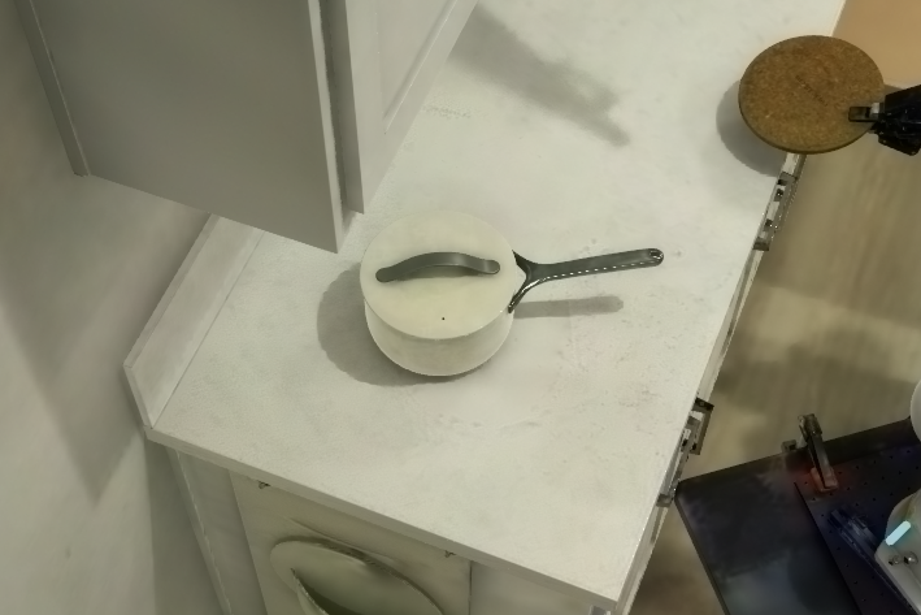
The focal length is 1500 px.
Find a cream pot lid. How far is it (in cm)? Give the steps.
Pixel: (468, 264)
Edges: (359, 274), (517, 274)
Size in the image = 517 - 359 = 158 px
Real size ≈ 20.1 cm
Depth = focal length × real size / size in the image = 1500 × 20.1 / 158 = 190.8 cm
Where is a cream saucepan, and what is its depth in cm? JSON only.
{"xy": [464, 346], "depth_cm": 191.1}
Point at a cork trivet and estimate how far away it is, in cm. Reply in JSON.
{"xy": [787, 92], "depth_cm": 207.7}
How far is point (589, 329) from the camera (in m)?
2.007
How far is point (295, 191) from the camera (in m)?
1.439
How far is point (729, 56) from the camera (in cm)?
222.9
